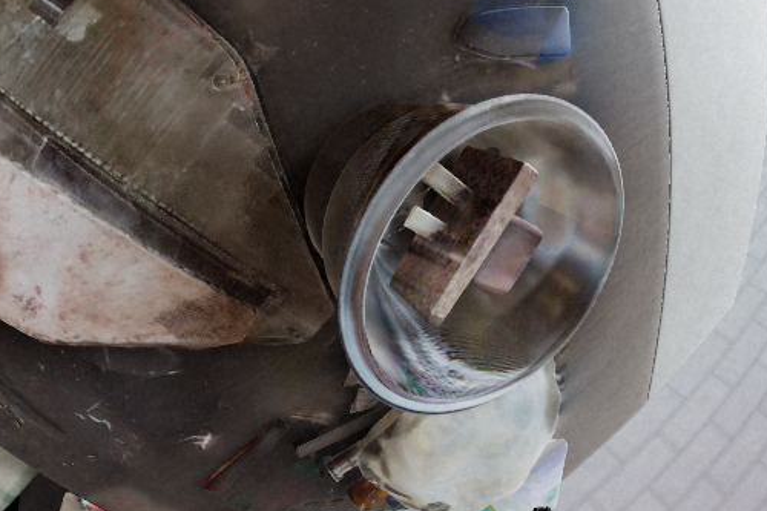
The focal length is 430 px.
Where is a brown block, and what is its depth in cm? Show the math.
Location: (444, 263)
Opposite edges: (438, 325), (501, 155)
Size in the image = √((501 − 438)² + (325 − 155)²) = 181 px
True size ≈ 7.3 cm
Distance = focal length × true size / size in the image = 430 × 7.3 / 181 = 17.3 cm
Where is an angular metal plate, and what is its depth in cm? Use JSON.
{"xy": [184, 227], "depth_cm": 16.8}
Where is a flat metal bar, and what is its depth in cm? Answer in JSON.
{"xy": [368, 416], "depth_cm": 30.5}
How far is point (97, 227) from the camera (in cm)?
14.5
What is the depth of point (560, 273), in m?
0.210
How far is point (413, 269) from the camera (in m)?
0.178
